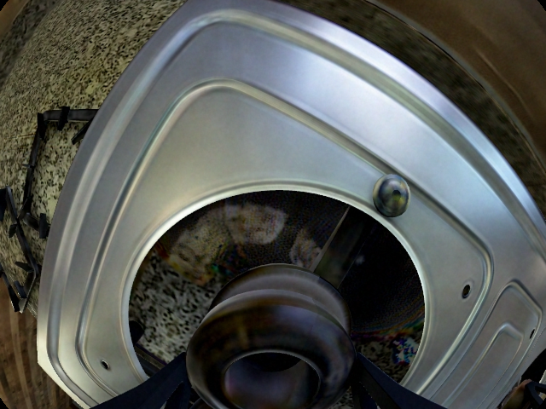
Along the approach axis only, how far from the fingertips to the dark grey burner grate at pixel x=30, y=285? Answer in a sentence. Counting only the direction the gripper points, the dark grey burner grate at pixel x=30, y=285 is ahead of the jaw tips by 3.8 inches.
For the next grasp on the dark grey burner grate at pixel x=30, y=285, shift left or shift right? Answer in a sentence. To bring the tool in line with the dark grey burner grate at pixel x=30, y=285, nudge it left.
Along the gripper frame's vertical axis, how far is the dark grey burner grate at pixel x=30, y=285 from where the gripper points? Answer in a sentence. The up/down move of the end effector in its own frame that lines it up with the dark grey burner grate at pixel x=30, y=285 is 3.1 inches down.
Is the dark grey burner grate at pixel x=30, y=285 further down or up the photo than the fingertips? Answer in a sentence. In the photo, the dark grey burner grate at pixel x=30, y=285 appears further up.
